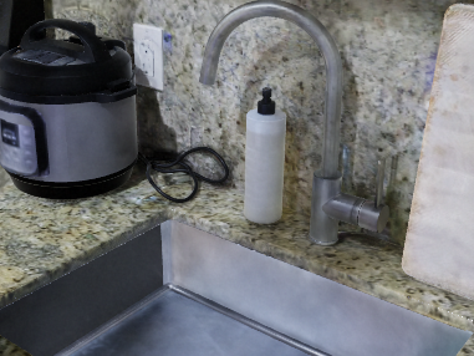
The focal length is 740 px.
Q1. At what distance from the camera does the black power cord at pixel <148, 162> appear?
A1. 1351 millimetres

Q2. What's the physical length of the cookware at pixel <92, 60>?
A2. 216 millimetres

Q3. Judging from the image, how far is the black power cord at pixel <148, 162> from the cookware at pixel <92, 60>?
A3. 239 millimetres

Q4. I'm about to grab the white soap bottle at pixel <260, 162>. How wide is it?
A4. 60 millimetres

